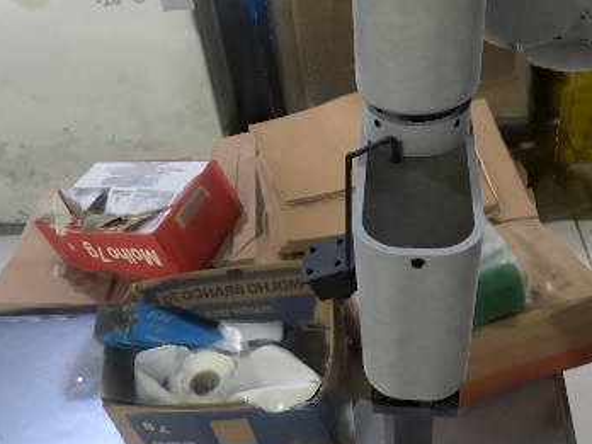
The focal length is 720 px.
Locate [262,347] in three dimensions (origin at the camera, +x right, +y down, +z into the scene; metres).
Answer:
(-0.029, 0.108, 0.630)

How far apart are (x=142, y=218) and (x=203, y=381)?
0.678 ft

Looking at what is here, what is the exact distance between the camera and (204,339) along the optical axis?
72.2 cm

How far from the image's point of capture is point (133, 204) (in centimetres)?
82.7

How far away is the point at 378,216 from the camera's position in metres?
0.270

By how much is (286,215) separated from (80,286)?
28.5cm

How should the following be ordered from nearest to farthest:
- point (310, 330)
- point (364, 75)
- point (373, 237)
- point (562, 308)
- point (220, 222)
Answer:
point (373, 237)
point (364, 75)
point (562, 308)
point (310, 330)
point (220, 222)

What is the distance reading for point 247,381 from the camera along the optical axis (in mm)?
620

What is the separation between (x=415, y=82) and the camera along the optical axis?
0.271m

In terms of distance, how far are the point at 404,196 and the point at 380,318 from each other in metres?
0.048

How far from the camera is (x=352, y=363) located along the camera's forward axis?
0.776m

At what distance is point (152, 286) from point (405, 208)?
0.522 metres

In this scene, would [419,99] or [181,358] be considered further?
[181,358]

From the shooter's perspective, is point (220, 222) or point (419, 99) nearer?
point (419, 99)

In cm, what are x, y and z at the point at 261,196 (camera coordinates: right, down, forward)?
(-4.2, -3.1, 85.5)

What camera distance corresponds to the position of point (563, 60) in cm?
45.1

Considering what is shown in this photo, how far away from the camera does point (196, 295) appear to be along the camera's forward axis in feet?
2.505
